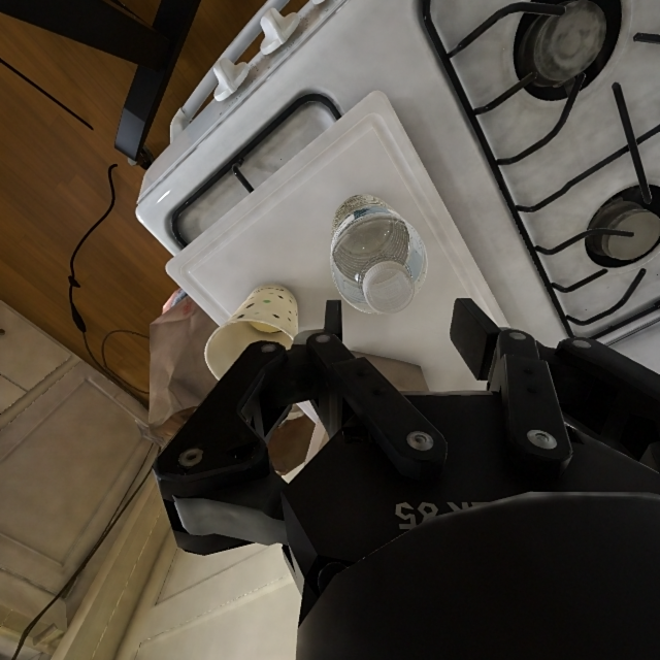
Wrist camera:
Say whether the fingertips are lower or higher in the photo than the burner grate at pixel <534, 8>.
In the photo, the fingertips appear lower than the burner grate at pixel <534, 8>.

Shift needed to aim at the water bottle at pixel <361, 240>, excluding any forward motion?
1.2 cm left and 2.3 cm up to line up with the water bottle at pixel <361, 240>.

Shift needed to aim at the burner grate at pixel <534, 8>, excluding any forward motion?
14.2 cm right and 17.8 cm up to line up with the burner grate at pixel <534, 8>.

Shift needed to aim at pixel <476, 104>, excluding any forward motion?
12.5 cm right and 11.5 cm up to line up with pixel <476, 104>.

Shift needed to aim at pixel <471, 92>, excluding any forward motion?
11.8 cm right and 12.6 cm up to line up with pixel <471, 92>.

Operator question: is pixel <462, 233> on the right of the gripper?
yep

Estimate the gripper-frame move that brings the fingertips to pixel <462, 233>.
In the gripper's frame, the offset from the fingertips to pixel <462, 233> is 12.6 cm right, 1.6 cm down and 26.5 cm forward.

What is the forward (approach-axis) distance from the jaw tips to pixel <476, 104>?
28.4 cm along the approach axis.

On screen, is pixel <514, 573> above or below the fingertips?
In the photo, pixel <514, 573> is below the fingertips.

